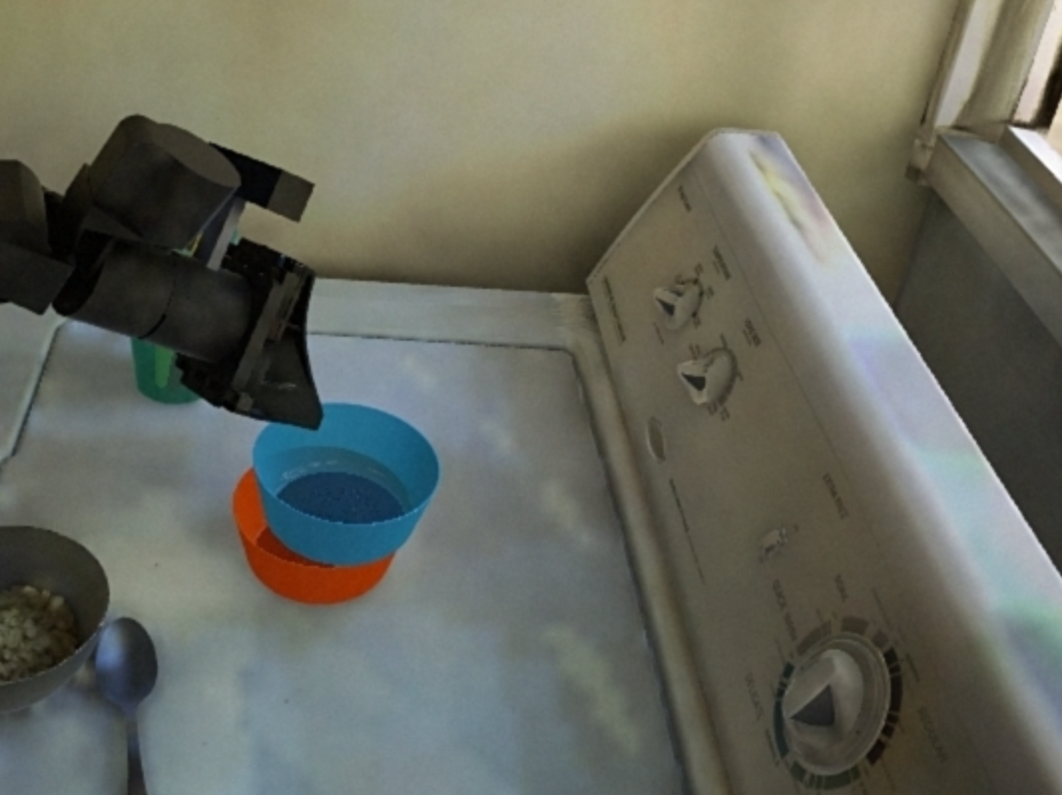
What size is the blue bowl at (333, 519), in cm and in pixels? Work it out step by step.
Actual span ≈ 11.7 cm
Edges: (257, 484), (437, 484)
Apparent span = 437 - 257 = 180 px
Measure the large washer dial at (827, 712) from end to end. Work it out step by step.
Actual span ≈ 6.7 cm
Edges: (805, 758), (862, 645)
Apparent span = sqrt((862 - 805)^2 + (758 - 645)^2) = 127 px
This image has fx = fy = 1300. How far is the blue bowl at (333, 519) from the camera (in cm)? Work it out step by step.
Depth = focal length * actual span / apparent span = 1300 * 11.7 / 180 = 84.5 cm
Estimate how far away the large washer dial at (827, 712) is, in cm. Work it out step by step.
Depth = focal length * actual span / apparent span = 1300 * 6.7 / 127 = 68.6 cm
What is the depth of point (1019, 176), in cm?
112.1
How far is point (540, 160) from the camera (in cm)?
119.8
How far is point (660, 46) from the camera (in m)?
1.15
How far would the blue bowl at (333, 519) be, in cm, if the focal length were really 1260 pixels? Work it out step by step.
Depth = focal length * actual span / apparent span = 1260 * 11.7 / 180 = 81.9 cm
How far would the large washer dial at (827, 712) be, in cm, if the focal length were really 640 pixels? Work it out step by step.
Depth = focal length * actual span / apparent span = 640 * 6.7 / 127 = 33.8 cm
